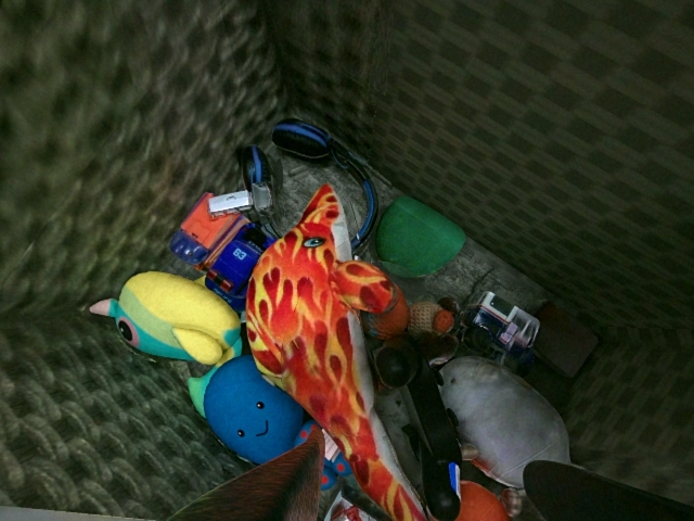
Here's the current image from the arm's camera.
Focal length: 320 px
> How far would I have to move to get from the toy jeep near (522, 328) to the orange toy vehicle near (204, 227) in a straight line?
Roughly 13.5 inches in a straight line.
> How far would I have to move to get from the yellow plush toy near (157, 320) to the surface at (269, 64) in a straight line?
Roughly 10.6 inches in a straight line.
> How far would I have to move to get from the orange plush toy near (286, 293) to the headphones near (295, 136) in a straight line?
Roughly 7.4 inches in a straight line.
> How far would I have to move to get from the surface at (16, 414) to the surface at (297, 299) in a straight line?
Roughly 7.4 inches in a straight line.
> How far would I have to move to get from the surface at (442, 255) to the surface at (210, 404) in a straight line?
Roughly 10.9 inches in a straight line.
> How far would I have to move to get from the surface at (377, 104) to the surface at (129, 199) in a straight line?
Roughly 9.4 inches in a straight line.
